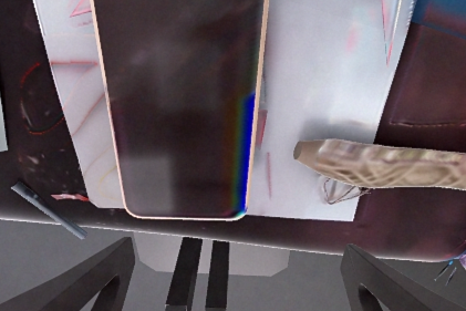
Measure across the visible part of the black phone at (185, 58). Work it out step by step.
Physical span: about 7.6 cm
Endpoints: (99, 58), (263, 58)
Apparent span = 263 - 99 = 164 px
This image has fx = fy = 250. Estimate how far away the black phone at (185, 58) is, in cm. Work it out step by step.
Distance from the camera = focal length * physical span / apparent span = 250 * 7.6 / 164 = 11.6 cm
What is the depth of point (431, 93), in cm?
15.7
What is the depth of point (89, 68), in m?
0.16
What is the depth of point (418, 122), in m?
0.16
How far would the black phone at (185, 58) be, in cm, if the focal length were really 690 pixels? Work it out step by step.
Distance from the camera = focal length * physical span / apparent span = 690 * 7.6 / 164 = 32.0 cm
